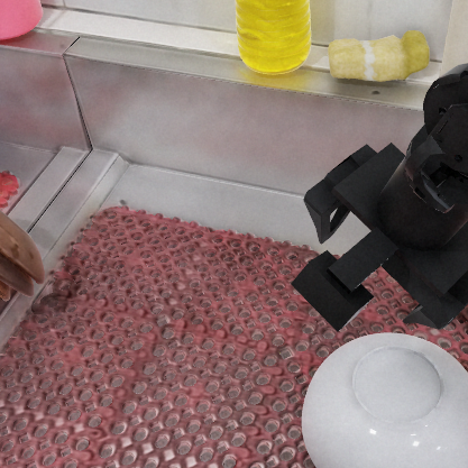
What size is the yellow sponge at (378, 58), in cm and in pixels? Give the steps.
Real size ≈ 10.8 cm
Opposite edges: (328, 64), (429, 52)
Size in pixels = √((429 - 328)² + (64 - 52)²) = 102 px
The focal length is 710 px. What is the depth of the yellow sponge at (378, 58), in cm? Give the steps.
Depth = focal length · real size / size in pixels = 710 · 10.8 / 102 = 75.2 cm
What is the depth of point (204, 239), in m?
0.856
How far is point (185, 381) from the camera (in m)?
0.727
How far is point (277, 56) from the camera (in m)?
0.776
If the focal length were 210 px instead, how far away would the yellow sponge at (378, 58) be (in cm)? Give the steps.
Depth = focal length · real size / size in pixels = 210 · 10.8 / 102 = 22.2 cm
